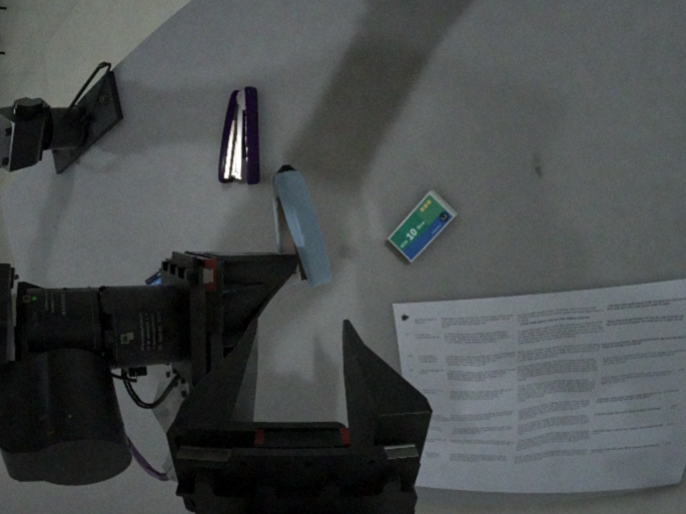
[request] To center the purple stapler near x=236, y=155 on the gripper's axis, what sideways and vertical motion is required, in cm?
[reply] 5.7 cm to the left and 8.4 cm up.
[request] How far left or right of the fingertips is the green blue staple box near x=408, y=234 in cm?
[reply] 8.7 cm to the right.
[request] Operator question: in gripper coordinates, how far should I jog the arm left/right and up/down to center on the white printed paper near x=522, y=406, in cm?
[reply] 19.6 cm to the right and 10.6 cm down.
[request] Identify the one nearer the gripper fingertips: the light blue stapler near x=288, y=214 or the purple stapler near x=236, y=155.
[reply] The light blue stapler.
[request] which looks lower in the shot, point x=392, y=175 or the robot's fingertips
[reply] The robot's fingertips.
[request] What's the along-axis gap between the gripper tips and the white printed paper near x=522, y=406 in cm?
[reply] 5.2 cm.
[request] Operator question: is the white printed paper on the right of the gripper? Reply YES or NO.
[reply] YES.
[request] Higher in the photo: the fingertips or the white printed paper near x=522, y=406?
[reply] The fingertips.
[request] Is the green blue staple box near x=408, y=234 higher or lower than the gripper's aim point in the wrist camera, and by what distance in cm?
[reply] 2.9 cm up.
